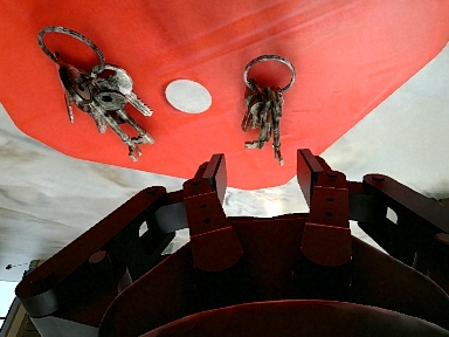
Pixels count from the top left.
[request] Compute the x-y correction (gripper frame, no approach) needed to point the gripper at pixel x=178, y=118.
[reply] 6.8 cm left, 1.7 cm up
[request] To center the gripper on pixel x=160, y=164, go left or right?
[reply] left
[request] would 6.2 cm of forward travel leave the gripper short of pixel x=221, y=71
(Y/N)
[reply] N
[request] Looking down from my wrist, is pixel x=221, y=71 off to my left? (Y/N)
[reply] Y
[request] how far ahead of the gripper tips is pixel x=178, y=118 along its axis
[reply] roughly 6.5 cm
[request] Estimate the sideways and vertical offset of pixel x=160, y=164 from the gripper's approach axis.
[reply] 10.7 cm left, 4.3 cm down
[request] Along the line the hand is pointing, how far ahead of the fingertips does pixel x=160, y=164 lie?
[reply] roughly 11.1 cm
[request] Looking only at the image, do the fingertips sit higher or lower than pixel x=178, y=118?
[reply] lower
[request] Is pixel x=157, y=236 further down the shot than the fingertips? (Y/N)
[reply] Y
